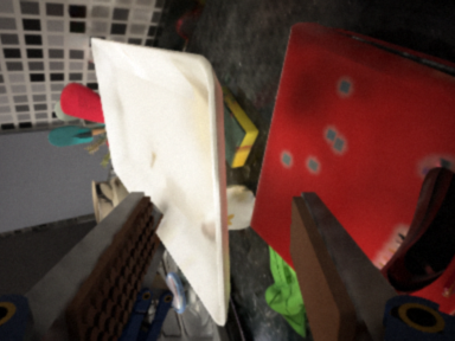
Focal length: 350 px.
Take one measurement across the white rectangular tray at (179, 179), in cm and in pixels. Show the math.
Real size ~ 13.5 cm
Edges: (152, 47), (196, 294)
Apparent size = sqrt((196 - 152)**2 + (294 - 47)**2) = 251 px
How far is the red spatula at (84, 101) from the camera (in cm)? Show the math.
Real size ~ 5.5 cm
Edges: (80, 118), (88, 87)
Apparent size = sqrt((88 - 80)**2 + (118 - 87)**2) = 32 px
Distance = focal length * real size / apparent size = 350 * 5.5 / 32 = 60.2 cm
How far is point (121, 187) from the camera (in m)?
0.544
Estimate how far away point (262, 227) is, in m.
0.362
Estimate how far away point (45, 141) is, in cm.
79.5
